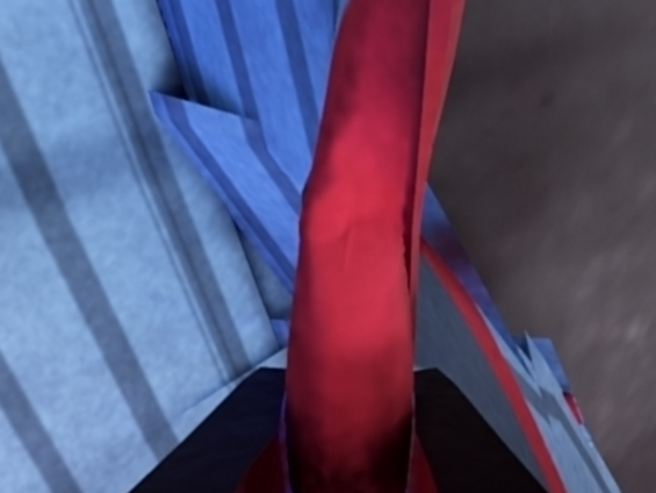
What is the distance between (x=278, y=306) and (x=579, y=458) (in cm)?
9.1

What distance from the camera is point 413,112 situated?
4.00 inches

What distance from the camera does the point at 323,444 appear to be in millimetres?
107

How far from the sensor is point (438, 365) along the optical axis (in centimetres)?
18.9

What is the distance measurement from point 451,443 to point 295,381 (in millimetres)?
16

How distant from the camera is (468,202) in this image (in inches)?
13.47

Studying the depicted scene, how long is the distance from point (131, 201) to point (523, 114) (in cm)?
14.0

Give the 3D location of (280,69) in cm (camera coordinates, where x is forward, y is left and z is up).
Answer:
(20.2, 0.9, 3.3)

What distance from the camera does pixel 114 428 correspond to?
0.914 ft

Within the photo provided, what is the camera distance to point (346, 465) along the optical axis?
10.8cm

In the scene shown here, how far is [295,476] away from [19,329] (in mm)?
154

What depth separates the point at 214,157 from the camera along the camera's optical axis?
0.821 ft

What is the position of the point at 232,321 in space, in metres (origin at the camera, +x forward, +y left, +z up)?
(0.288, 0.025, -0.019)

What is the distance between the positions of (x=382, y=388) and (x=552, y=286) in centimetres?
29.2

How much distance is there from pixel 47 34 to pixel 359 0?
13.8 cm

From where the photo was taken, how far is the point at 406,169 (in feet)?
0.34

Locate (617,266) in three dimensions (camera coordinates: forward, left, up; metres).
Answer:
(0.408, -0.109, -0.008)

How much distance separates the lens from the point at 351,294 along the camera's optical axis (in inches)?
4.13
